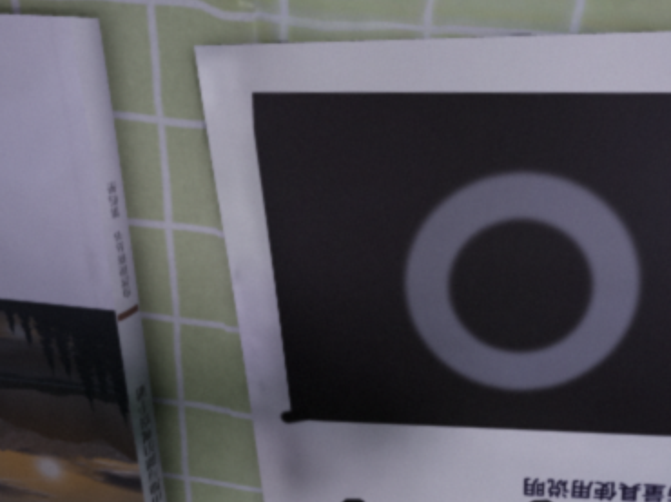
Prompt: Pixel (595, 359) is it farther from camera than pixel (129, 428)?
Response: No.

Prompt: What depth would a depth sensor at the camera report for pixel (312, 240)? [cm]
Response: 24.1

Prompt: Please estimate how far pixel (60, 174) lies from pixel (129, 428). [cm]
Response: 10.4

Prompt: Is pixel (60, 174) nearer to the camera than pixel (563, 109), or the other way round?
Response: pixel (563, 109)

Prompt: How far off is pixel (561, 87) from whoever took this picture? [cm]
Response: 20.4

